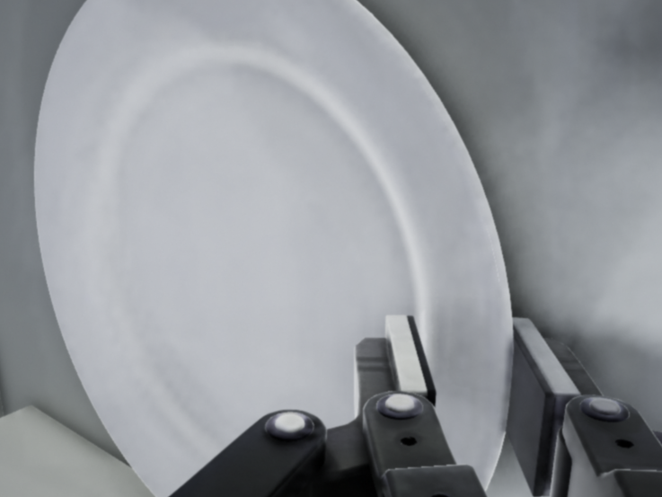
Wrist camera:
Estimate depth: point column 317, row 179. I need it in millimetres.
approx. 188 millimetres
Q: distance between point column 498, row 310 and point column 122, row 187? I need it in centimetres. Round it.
approx. 15 centimetres
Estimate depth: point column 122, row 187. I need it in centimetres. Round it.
approx. 24 centimetres
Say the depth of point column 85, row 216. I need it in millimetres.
approx. 249 millimetres
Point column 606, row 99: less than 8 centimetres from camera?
no
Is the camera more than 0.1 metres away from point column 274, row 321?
yes
